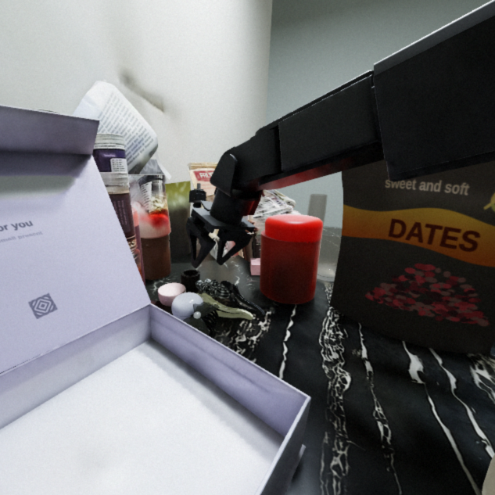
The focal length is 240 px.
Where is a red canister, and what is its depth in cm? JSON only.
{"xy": [296, 269], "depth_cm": 40.4}
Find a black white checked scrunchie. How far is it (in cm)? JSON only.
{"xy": [223, 293], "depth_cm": 40.4}
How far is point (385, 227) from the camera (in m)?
0.324
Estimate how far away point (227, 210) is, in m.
0.374
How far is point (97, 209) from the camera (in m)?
0.317
